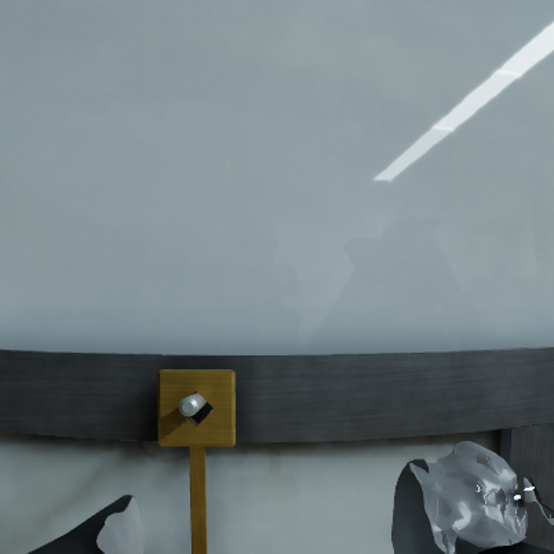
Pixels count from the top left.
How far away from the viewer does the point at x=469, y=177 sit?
19.5 centimeters
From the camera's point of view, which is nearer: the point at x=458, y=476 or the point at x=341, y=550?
the point at x=458, y=476
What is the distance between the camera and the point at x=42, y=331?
17.7 centimeters
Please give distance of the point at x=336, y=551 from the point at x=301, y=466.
3.9 centimeters
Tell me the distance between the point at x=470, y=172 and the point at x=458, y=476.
15.0 centimeters
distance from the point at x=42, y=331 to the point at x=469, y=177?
17.6 centimeters
